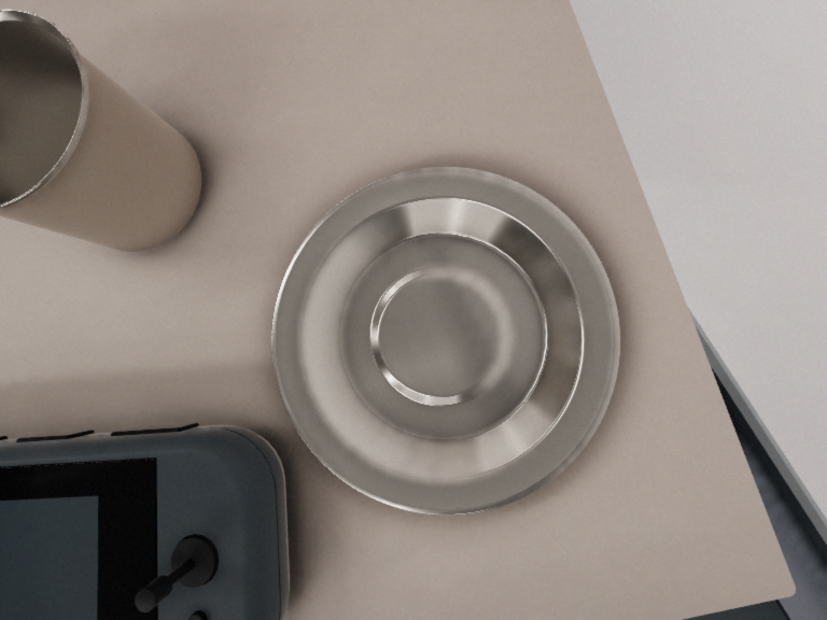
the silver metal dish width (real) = 13.6 cm.
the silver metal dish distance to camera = 16.5 cm.
